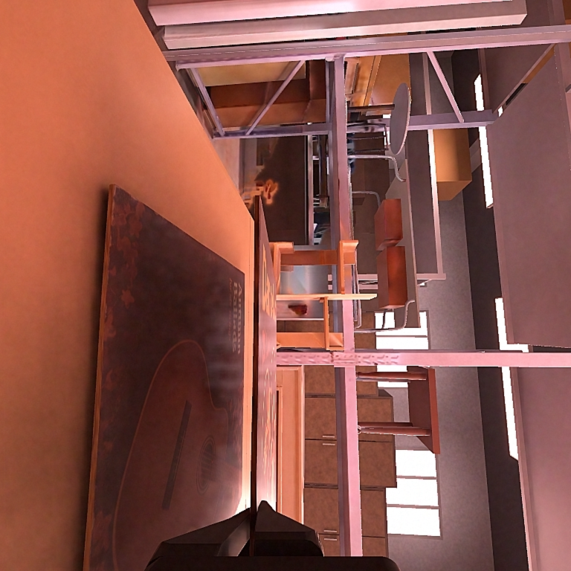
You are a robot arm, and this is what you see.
Please tell me the depth of the brown guitar album seen at x=155, y=319 as seen from the camera. (in centimetres) A rough figure will do. Say it as you would aloud.
twenty centimetres
which is nearer, pixel x=29, y=422 or pixel x=160, y=392
pixel x=29, y=422
Tell me how much more distant pixel x=89, y=413 is than pixel x=278, y=561. (in centimetres) A rough figure will do. Say it as you would aloud.
six centimetres
From where this photo was taken, how far away is pixel x=33, y=322? (in centimetres) A rough figure will do. Say it as you would aloud.
twelve centimetres
